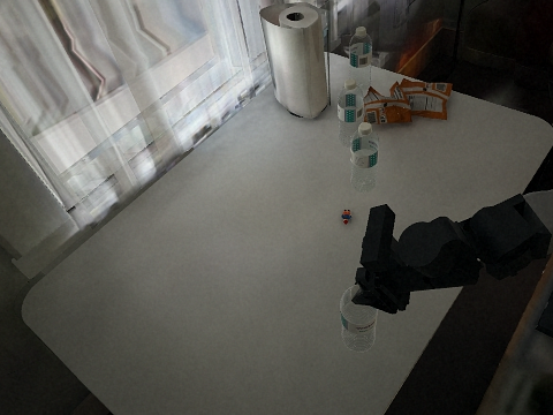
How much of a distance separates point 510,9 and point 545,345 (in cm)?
146.5

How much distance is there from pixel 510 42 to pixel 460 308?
3.676ft

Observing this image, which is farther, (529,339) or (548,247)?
(529,339)

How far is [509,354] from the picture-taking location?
862 mm

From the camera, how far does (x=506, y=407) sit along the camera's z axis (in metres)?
0.806

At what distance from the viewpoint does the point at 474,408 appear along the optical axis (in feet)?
4.900

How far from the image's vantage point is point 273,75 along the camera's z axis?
4.260 feet

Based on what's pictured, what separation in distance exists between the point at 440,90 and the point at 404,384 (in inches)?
39.13

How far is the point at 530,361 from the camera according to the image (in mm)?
849

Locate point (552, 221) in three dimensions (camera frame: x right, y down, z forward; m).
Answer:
(0.322, 0.017, 0.526)

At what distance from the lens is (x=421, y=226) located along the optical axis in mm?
545

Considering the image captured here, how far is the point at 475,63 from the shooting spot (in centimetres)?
203.8

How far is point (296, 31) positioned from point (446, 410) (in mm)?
1288

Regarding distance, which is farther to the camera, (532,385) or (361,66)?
(361,66)

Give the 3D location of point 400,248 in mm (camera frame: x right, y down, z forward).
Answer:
(154, 50, 553)

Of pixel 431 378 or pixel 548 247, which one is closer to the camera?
pixel 548 247

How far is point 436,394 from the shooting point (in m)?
1.535
